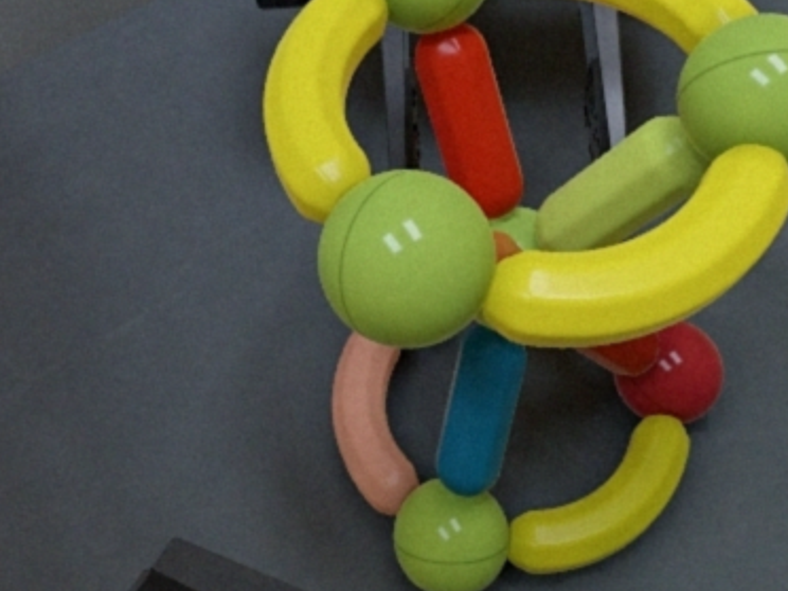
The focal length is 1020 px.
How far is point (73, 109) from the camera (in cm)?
46.2
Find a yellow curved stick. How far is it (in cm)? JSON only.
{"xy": [619, 278], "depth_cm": 18.6}
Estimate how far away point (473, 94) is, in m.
0.250
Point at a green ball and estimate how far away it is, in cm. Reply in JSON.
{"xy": [769, 92], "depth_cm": 19.8}
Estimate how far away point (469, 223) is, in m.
0.185
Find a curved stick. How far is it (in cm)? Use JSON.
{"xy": [375, 477], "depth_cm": 31.0}
